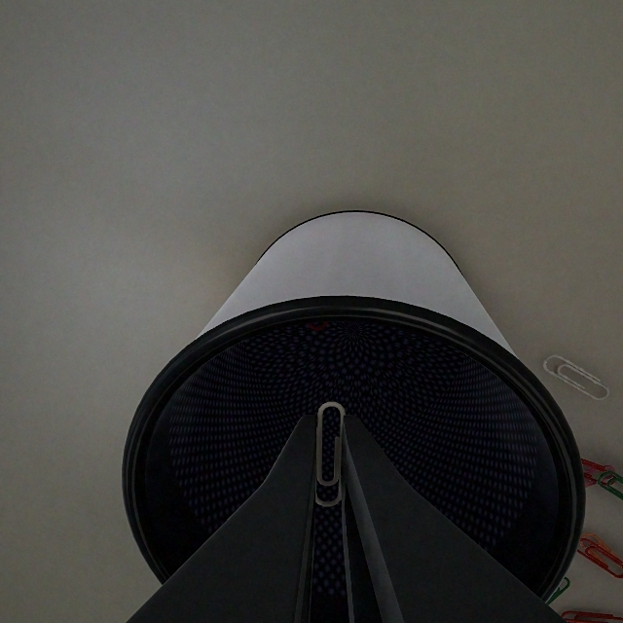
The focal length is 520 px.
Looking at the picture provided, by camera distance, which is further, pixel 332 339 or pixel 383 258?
pixel 332 339

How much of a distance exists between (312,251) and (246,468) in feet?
0.228

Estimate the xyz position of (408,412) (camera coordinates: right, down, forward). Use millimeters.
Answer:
(36, 37, 191)

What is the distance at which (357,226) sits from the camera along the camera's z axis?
0.481ft

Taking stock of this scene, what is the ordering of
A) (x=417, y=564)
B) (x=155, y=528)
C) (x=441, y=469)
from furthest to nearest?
(x=441, y=469) > (x=155, y=528) > (x=417, y=564)

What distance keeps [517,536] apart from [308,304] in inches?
2.82

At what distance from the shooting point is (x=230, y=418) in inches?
6.21

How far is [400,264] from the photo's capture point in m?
0.111

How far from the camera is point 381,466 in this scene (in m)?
0.088

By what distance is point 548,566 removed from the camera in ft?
0.311

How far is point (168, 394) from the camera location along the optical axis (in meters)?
0.090

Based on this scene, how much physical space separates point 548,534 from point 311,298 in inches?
2.57

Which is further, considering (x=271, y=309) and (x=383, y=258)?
(x=383, y=258)

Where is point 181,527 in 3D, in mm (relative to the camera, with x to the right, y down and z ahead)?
(-29, 48, 115)

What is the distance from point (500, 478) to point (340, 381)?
7.5 cm

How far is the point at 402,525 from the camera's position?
6.9cm

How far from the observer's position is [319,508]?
0.503ft
